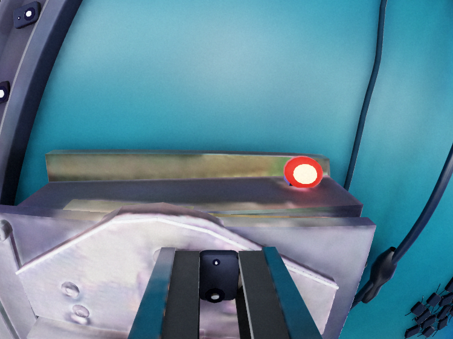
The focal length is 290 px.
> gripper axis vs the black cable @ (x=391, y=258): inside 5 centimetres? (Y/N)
N
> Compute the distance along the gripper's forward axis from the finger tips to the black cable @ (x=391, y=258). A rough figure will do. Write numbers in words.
five centimetres
